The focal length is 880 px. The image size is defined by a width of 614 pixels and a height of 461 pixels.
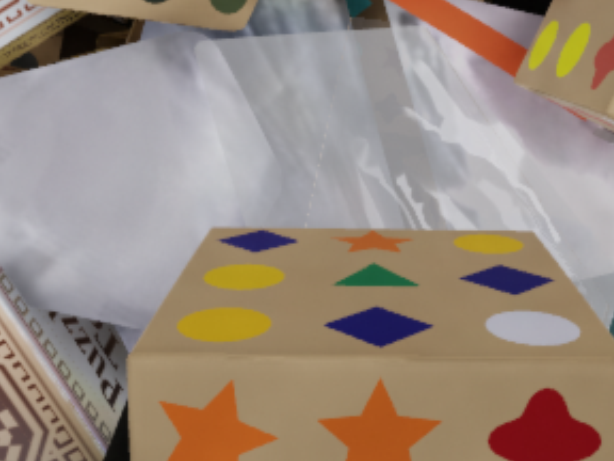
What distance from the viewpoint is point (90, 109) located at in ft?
0.662

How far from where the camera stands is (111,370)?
24.3cm

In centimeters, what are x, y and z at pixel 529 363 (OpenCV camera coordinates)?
(2.5, 1.5, 9.7)

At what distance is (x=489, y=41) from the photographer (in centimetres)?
20.5

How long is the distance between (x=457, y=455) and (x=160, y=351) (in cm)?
3.5

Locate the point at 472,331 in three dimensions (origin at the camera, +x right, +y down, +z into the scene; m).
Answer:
(0.020, 0.012, 0.105)

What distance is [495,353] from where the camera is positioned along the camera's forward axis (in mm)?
99

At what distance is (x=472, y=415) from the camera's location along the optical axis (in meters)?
0.099

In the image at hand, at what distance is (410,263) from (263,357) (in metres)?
0.040

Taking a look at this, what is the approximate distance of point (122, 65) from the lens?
0.655 feet

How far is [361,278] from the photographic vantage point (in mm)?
124

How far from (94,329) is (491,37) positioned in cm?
13.1

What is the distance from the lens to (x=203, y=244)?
141 millimetres

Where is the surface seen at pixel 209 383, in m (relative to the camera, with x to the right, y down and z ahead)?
(-0.011, 0.017, 0.099)

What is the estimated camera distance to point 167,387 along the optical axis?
9.9cm
